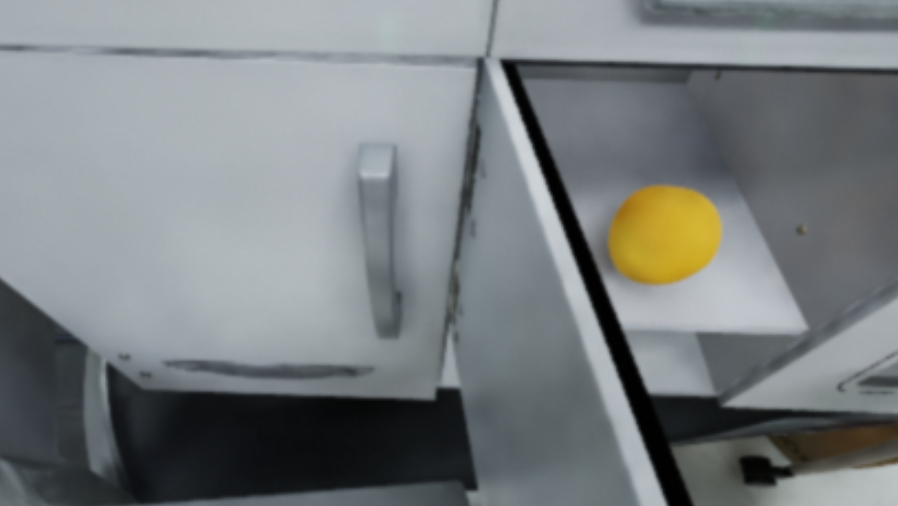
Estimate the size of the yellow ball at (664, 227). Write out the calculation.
Actual span: about 6.0 cm
Endpoints: (664, 187), (664, 283)
Apparent span = 283 - 187 = 96 px
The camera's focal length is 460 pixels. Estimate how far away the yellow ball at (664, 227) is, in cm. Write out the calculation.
Depth = focal length * actual span / apparent span = 460 * 6.0 / 96 = 28.8 cm
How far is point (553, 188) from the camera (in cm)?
11.7
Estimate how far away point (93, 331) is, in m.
0.306
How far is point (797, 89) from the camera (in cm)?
31.4
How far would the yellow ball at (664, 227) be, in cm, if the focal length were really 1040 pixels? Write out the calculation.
Depth = focal length * actual span / apparent span = 1040 * 6.0 / 96 = 65.0 cm
